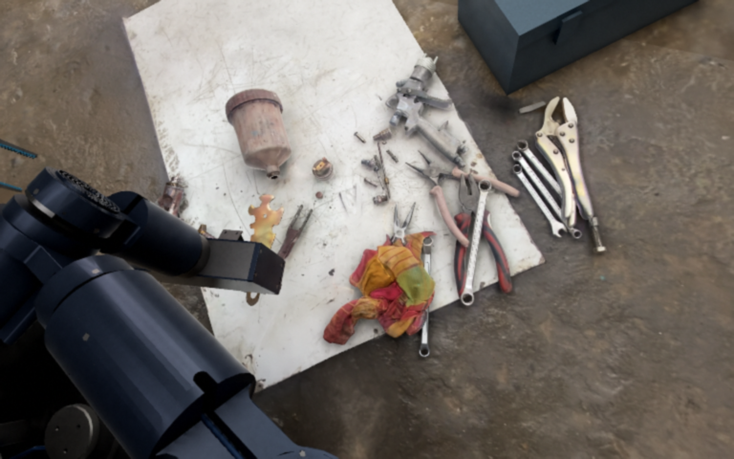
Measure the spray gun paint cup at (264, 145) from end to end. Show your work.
Actual size: about 13.2 cm
Opposite edges: (251, 101), (275, 178)
Apparent size = sqrt((275 - 251)^2 + (178 - 101)^2) = 81 px
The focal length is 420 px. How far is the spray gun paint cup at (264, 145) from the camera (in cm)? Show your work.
Depth = focal length * actual size / apparent size = 420 * 13.2 / 81 = 68.4 cm
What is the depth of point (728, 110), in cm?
63.9
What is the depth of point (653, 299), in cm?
59.4
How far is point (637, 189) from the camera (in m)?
0.636
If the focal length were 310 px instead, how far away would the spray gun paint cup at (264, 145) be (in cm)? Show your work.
Depth = focal length * actual size / apparent size = 310 * 13.2 / 81 = 50.5 cm
